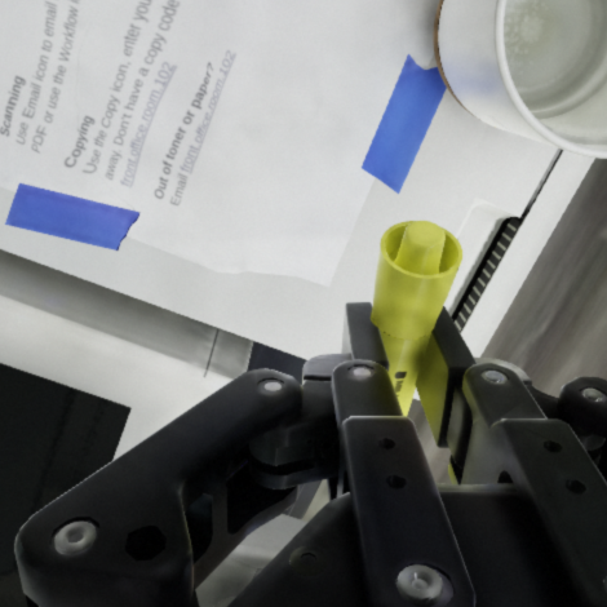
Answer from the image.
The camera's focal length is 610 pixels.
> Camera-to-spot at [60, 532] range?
The depth of the spot at [60, 532] is 82 millimeters.
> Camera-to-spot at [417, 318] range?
The depth of the spot at [417, 318] is 142 millimeters.
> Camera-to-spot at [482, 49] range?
The depth of the spot at [482, 49] is 207 millimeters.
